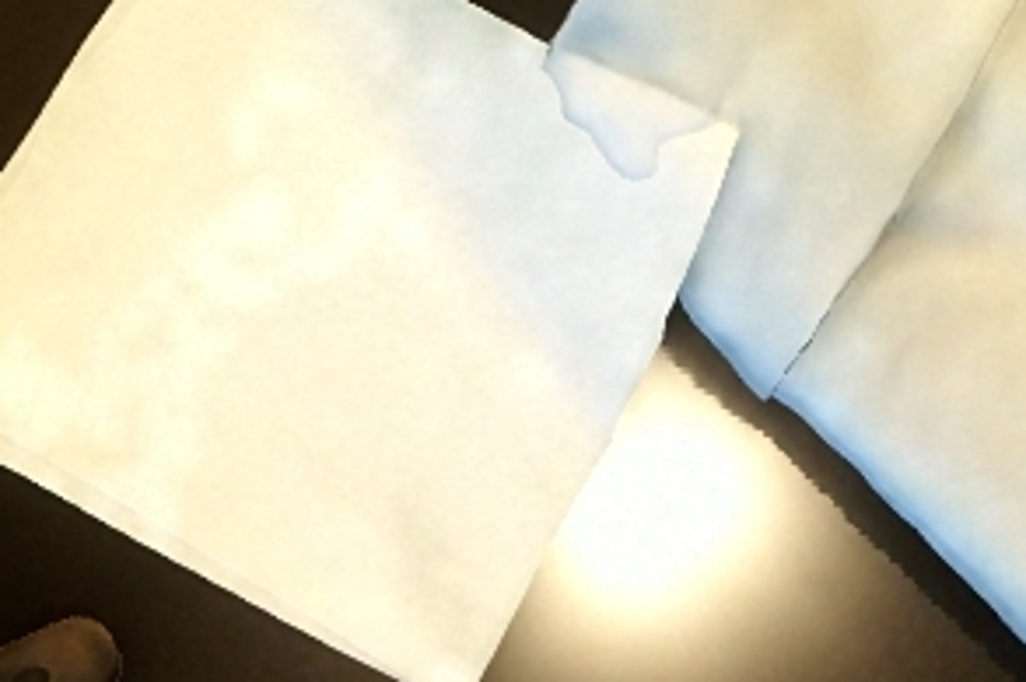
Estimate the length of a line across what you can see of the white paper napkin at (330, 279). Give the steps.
Actual size ≈ 16.7 cm
Endpoints: (35, 123), (616, 431)
Size in the image = √((616 - 35)² + (431 - 123)²) = 658 px
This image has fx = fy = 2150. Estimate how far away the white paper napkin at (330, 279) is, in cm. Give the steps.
Distance from the camera = focal length · actual size / size in the image = 2150 · 16.7 / 658 = 54.6 cm
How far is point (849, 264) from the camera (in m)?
0.54
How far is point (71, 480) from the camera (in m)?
0.52
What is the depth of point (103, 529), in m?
0.52
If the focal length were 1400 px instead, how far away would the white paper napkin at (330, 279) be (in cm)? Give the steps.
Distance from the camera = focal length · actual size / size in the image = 1400 · 16.7 / 658 = 35.5 cm
